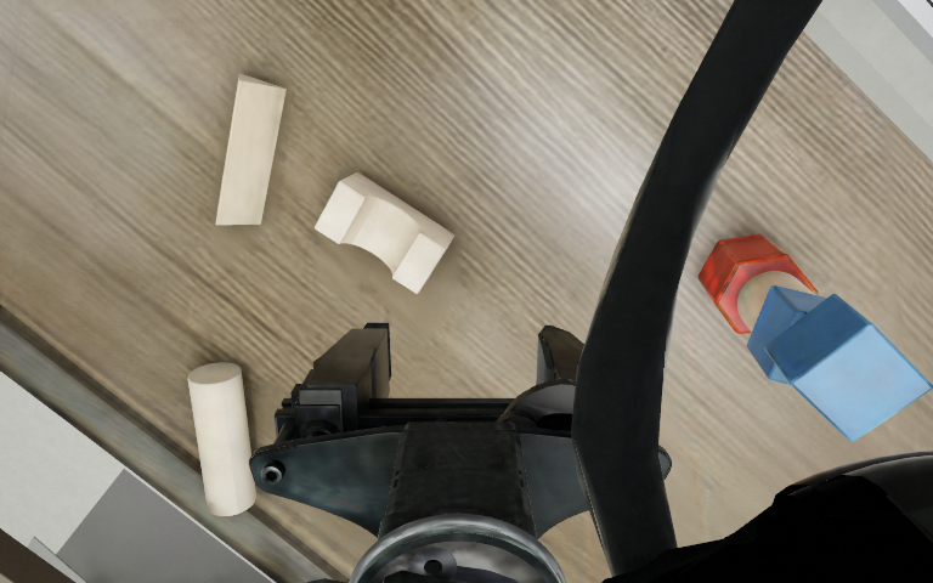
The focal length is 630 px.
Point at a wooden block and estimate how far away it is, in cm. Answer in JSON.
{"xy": [410, 231], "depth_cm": 31.6}
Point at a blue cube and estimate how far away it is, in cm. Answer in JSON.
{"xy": [831, 339], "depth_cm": 19.8}
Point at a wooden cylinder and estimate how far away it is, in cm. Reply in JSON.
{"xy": [232, 436], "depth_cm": 36.7}
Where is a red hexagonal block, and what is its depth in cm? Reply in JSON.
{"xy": [721, 284], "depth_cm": 28.5}
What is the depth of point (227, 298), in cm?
36.5
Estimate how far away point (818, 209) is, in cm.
30.3
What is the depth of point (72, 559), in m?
1.473
